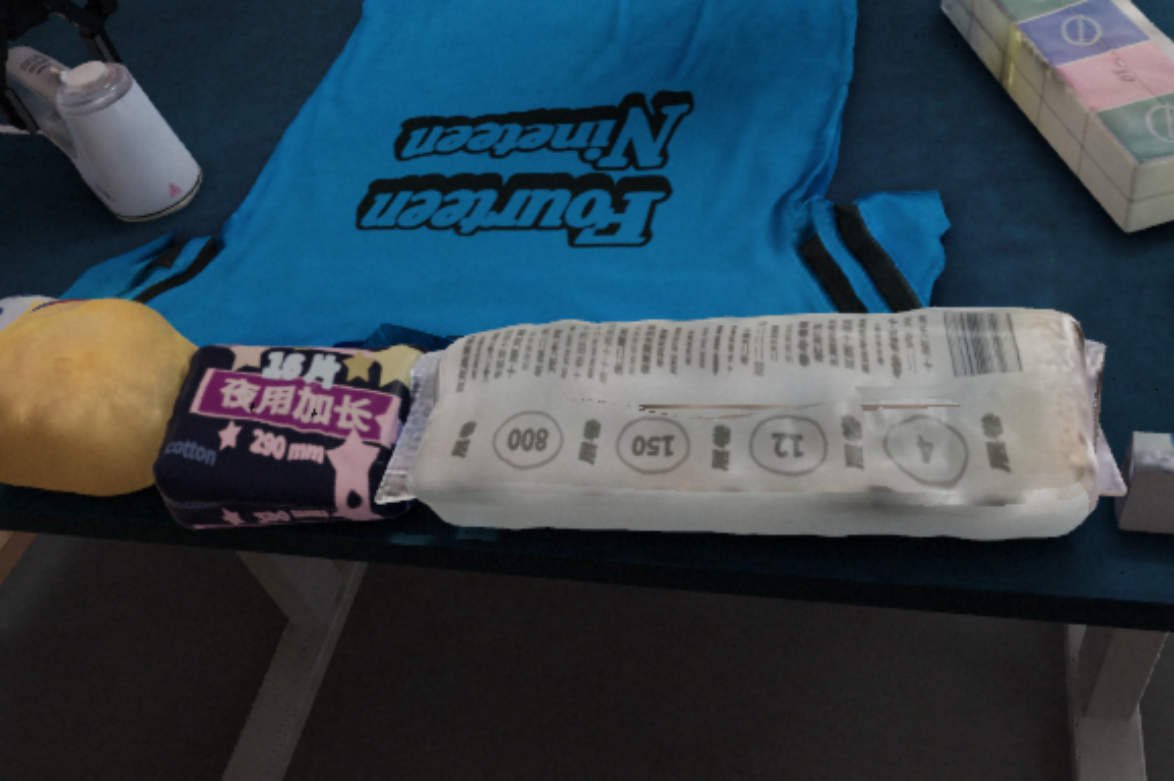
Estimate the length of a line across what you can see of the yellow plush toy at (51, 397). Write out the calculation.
True size: about 11.2 cm
Edge pixels: (22, 485), (85, 299)
Apparent size = sqrt((85 - 22)^2 + (485 - 299)^2) = 196 px
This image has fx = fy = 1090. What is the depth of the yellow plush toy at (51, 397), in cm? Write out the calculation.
Depth = focal length * true size / apparent size = 1090 * 11.2 / 196 = 62.3 cm
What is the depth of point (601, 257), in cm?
69.7
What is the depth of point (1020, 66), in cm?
69.4
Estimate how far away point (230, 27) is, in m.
1.02
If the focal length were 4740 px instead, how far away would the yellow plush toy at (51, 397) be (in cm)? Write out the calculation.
Depth = focal length * true size / apparent size = 4740 * 11.2 / 196 = 270.9 cm
